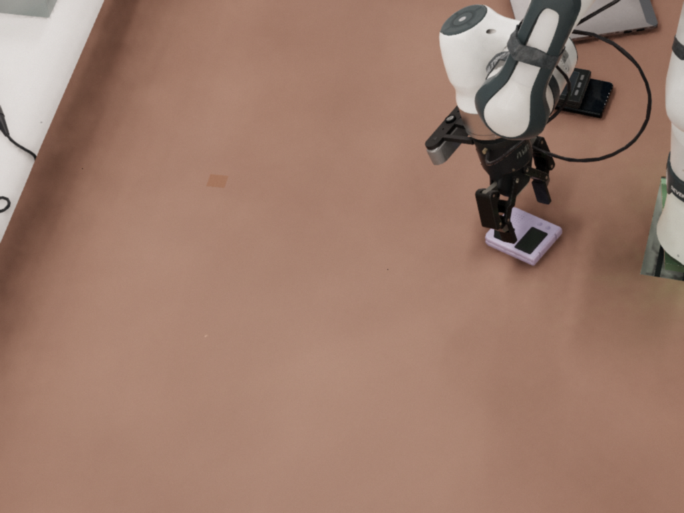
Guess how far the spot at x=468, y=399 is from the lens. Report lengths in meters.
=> About 3.48 m.
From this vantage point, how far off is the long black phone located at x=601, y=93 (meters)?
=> About 3.86 m.
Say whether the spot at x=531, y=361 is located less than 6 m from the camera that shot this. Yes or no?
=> Yes.
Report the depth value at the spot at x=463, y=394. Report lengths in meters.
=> About 3.49 m.
